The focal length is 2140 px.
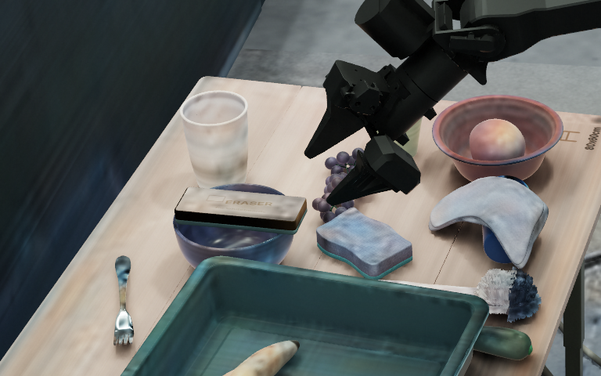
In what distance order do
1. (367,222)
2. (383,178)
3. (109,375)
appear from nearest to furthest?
1. (383,178)
2. (109,375)
3. (367,222)

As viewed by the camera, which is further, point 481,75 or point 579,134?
point 579,134

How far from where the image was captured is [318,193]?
269.4 centimetres

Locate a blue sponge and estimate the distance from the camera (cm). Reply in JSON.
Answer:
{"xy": [354, 230], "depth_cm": 257.2}

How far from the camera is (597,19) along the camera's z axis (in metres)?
2.23

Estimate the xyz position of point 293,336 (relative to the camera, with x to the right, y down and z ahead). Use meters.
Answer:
(-0.008, 0.169, 2.439)

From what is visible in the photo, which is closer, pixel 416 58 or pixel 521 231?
pixel 416 58

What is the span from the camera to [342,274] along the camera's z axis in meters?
2.42

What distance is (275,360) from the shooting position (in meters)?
2.36

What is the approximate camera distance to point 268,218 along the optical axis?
248.8cm

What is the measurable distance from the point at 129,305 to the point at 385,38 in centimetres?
49.6

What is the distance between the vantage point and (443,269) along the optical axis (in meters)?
2.54

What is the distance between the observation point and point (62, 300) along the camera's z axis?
2538 mm

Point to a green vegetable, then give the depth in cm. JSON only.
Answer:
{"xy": [502, 344], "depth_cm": 236.4}

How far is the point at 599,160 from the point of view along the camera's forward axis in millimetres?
2709

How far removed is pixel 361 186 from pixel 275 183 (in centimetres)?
44.6

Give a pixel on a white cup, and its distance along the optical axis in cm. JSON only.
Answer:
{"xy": [225, 161], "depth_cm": 267.1}

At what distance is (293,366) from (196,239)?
0.876 feet

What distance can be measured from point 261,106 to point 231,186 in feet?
1.03

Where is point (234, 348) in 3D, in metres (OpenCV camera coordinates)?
(-0.075, 0.181, 2.424)

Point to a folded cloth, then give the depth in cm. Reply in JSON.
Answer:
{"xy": [484, 207], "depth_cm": 253.6}
